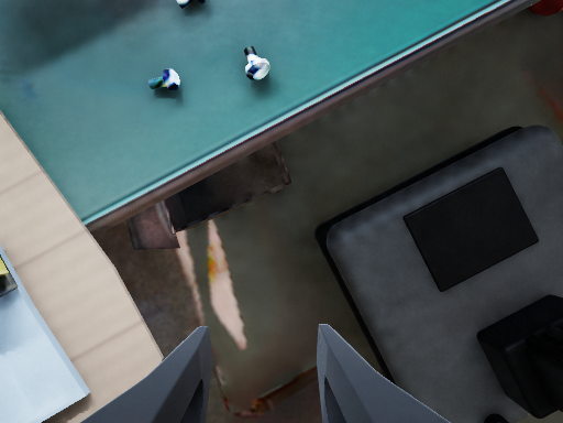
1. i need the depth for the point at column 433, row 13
0.165 metres
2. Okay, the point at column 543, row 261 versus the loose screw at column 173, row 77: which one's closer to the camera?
the loose screw at column 173, row 77
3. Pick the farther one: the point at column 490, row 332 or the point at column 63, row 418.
the point at column 490, row 332
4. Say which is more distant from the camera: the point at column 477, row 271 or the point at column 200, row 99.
the point at column 477, row 271
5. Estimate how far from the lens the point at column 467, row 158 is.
0.706 metres
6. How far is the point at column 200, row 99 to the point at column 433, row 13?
0.107 metres
